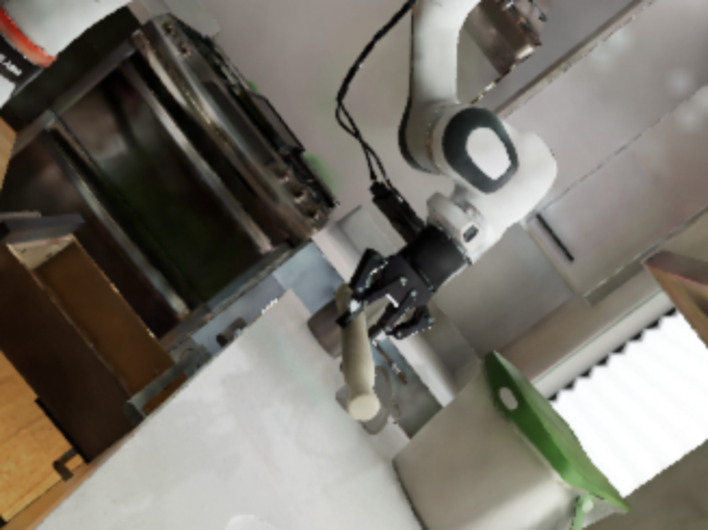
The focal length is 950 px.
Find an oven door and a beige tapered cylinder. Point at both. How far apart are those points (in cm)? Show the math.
Oven door: pixel (221, 234), depth ≈ 266.4 cm
Beige tapered cylinder: pixel (351, 355), depth ≈ 114.9 cm
Offset across the image ≈ 41.7 cm
Depth offset = 266.4 − 114.9 = 151.5 cm
Total distance = √(offset across the image² + depth offset²) = √(41.7² + 151.5²) = 157.1 cm
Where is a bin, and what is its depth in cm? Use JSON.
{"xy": [466, 464], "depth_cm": 126.7}
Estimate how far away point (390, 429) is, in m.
1.557
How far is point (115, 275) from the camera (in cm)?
270.0
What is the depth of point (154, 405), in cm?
159.2
